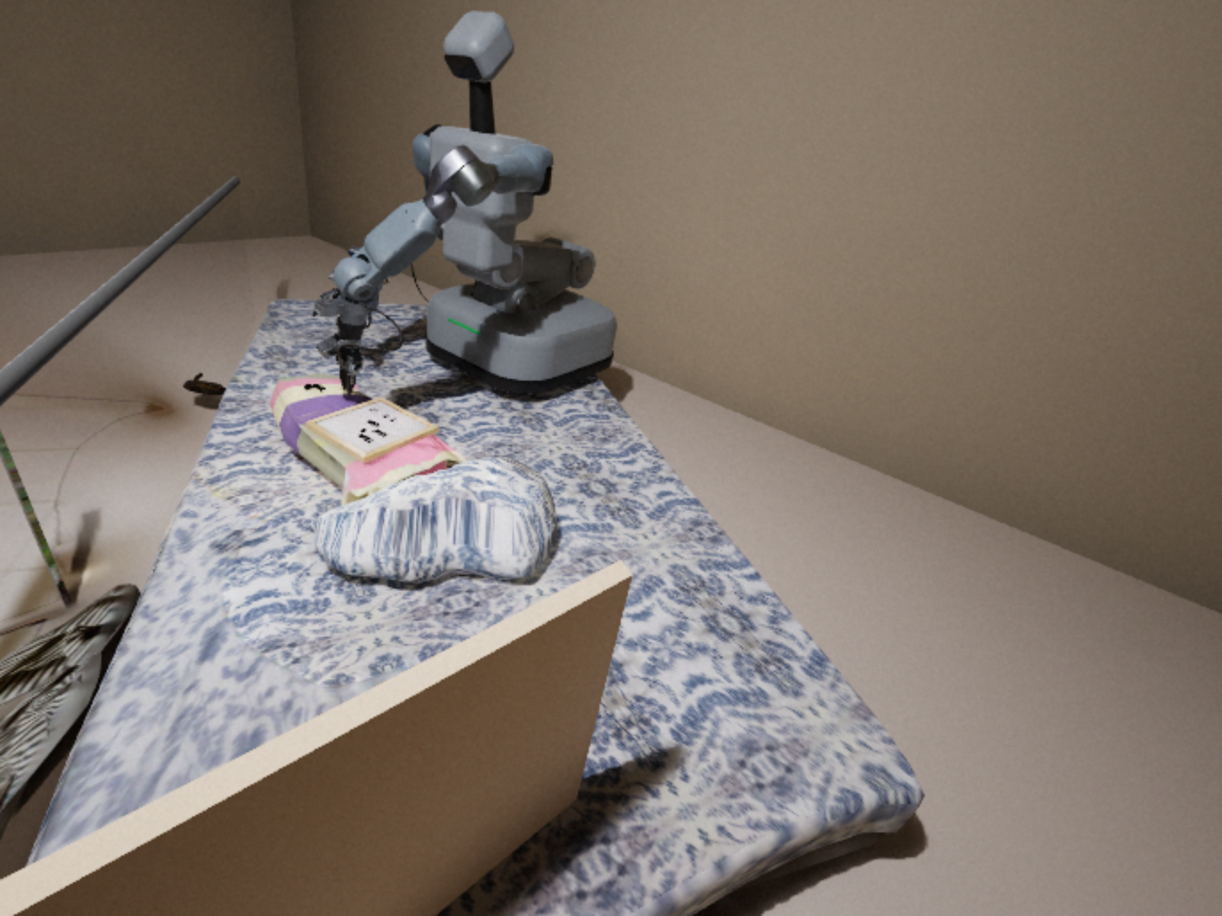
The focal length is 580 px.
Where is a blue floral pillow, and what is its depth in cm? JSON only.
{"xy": [502, 504], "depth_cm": 121.3}
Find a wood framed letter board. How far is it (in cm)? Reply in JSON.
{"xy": [401, 433], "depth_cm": 144.8}
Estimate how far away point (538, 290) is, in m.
2.03
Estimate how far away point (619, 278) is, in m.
2.79
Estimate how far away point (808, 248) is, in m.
2.22
